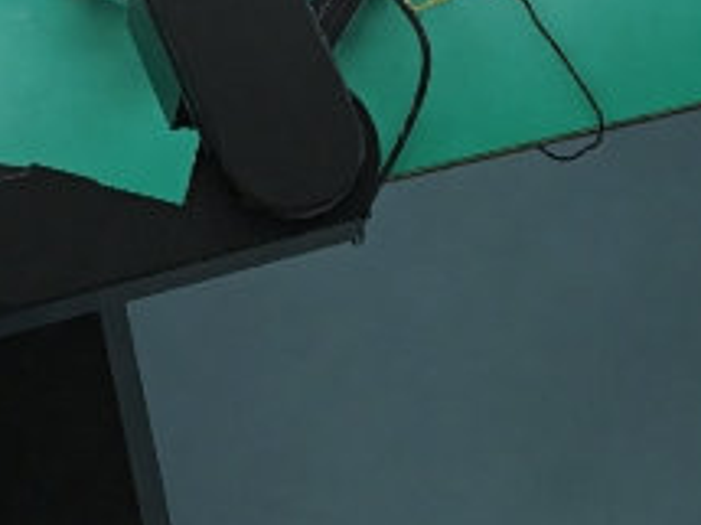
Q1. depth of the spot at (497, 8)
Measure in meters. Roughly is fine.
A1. 1.22 meters

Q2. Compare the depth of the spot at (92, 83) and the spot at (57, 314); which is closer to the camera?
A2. the spot at (57, 314)

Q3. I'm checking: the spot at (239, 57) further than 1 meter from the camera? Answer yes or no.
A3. no

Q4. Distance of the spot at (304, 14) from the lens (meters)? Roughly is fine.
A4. 0.84 meters

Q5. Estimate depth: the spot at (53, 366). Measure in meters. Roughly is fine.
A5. 1.70 meters

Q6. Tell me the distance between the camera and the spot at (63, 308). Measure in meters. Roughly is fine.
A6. 0.83 meters

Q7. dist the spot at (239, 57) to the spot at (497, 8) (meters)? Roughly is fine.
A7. 0.43 meters

